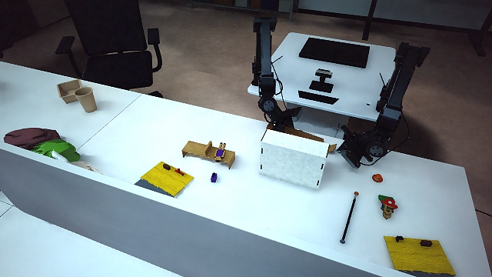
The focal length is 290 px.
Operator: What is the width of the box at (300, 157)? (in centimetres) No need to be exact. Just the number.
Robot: 23
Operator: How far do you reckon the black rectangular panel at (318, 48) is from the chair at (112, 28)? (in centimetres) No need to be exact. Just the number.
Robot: 153
